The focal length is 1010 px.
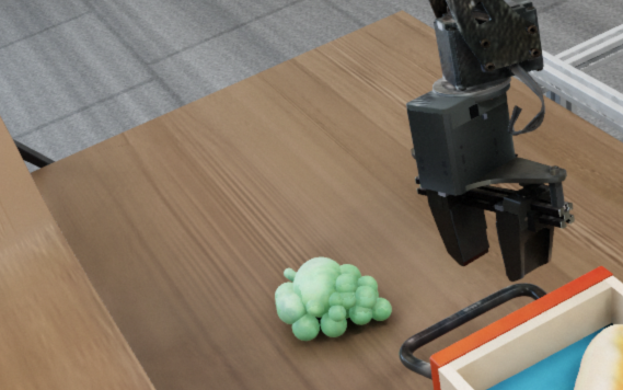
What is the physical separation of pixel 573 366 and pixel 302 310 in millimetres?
190

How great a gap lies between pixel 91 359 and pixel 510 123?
0.815 ft

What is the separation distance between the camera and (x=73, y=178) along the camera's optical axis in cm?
90.0

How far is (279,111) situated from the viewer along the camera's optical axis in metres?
0.930

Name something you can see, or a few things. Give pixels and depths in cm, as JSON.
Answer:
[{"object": "green toy grapes", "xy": [301, 301], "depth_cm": 69.0}]

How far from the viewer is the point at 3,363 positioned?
1.772 feet

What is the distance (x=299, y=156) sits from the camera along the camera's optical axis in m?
0.869

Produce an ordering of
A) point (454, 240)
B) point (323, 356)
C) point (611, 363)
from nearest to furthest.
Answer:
1. point (611, 363)
2. point (454, 240)
3. point (323, 356)

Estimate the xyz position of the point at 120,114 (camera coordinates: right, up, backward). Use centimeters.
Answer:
(-45.1, 19.1, -237.2)

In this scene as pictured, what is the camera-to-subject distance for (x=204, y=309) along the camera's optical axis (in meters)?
0.738

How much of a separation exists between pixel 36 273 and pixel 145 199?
264 millimetres

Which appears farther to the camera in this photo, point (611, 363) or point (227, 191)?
point (227, 191)

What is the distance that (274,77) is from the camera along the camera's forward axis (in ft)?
3.212

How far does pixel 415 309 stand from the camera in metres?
0.705

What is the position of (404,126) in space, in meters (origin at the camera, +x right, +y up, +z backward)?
(0.079, 0.059, -0.878)

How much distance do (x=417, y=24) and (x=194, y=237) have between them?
0.350m

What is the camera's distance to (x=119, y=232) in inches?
32.50

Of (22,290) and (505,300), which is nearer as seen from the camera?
(22,290)
